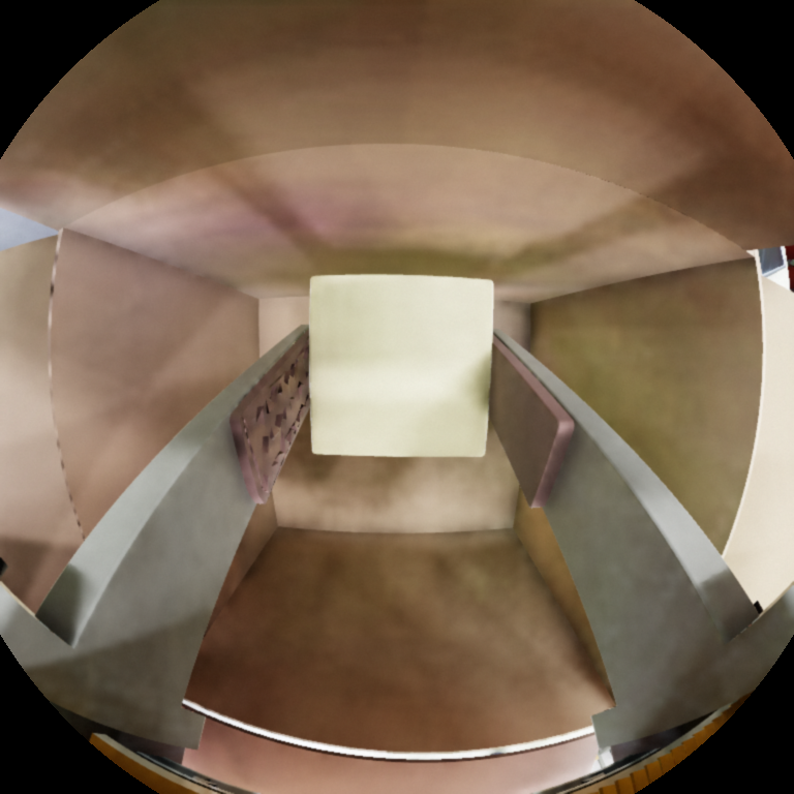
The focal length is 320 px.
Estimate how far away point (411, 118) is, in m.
0.026
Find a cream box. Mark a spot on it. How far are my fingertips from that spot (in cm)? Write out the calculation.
Where the fingertips would meet: pixel (399, 357), depth ≈ 9.8 cm
Cream box: pixel (397, 379), depth ≈ 8.3 cm
Ahead = object depth - fingertip depth = 8.3 - 9.8 = -1.5 cm
Right of the fingertips ≈ -0.1 cm
Down from the fingertips ≈ 0.8 cm
Total distance = √(ahead² + right² + down²) = √((-1.5)² + (-0.1)² + 0.8²) = 1.7 cm
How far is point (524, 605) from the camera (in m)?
0.114
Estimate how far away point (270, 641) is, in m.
0.091
